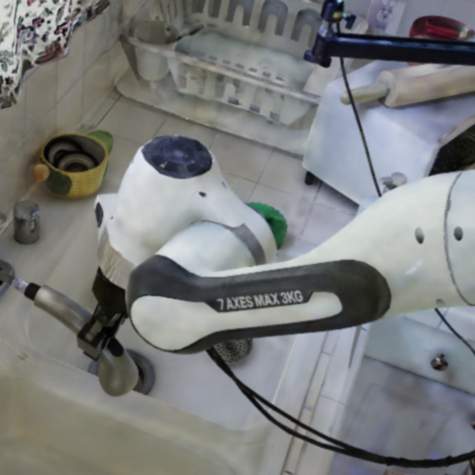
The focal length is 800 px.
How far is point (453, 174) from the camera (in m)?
0.642
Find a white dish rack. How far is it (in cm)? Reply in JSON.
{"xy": [235, 45], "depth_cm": 180.2}
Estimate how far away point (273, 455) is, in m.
1.088
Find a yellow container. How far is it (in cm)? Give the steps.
Position in the image: (59, 180)
Edge pixels: (39, 164), (108, 164)
Size in the image = 108 - 39 = 69 px
Actual size ≈ 11.8 cm
Distance from the camera = focal length · actual size / size in the image = 800 · 11.8 / 69 = 136.8 cm
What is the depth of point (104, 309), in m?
0.927
